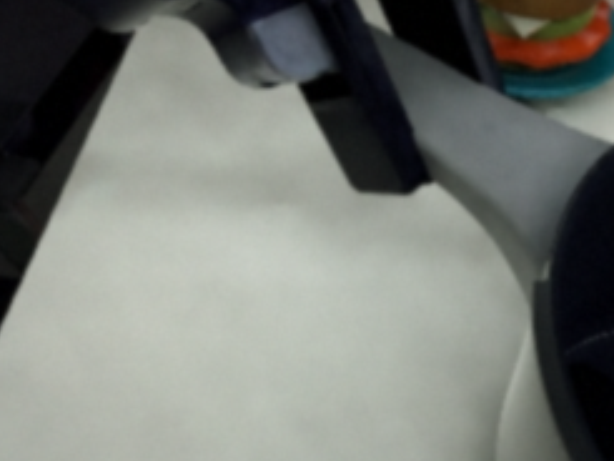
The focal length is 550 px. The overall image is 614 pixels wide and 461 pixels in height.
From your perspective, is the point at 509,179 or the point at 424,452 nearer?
the point at 509,179

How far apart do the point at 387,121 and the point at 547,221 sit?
35 mm

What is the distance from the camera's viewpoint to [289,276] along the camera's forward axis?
0.19 metres

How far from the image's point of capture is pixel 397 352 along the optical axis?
6.42 inches

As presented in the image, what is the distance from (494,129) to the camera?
10.7cm

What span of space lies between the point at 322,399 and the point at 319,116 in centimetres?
8.0

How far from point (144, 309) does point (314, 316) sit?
0.05m

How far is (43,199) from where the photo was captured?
1.33 metres

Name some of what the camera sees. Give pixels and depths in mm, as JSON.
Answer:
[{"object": "toy burger lettuce", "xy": [504, 26], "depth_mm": 220}]

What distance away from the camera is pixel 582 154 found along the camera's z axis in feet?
0.33

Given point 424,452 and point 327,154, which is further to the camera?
point 327,154

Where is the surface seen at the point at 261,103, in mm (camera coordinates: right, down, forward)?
(-13, -48, 241)

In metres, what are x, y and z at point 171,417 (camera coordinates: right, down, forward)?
(-0.034, 0.052, 0.163)

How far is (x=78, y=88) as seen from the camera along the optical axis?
11.39 inches

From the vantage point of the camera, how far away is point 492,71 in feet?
0.38

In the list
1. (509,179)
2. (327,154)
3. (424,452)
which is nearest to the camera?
(509,179)

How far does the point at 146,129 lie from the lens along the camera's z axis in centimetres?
23.8

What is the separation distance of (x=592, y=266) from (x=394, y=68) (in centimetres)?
6.6
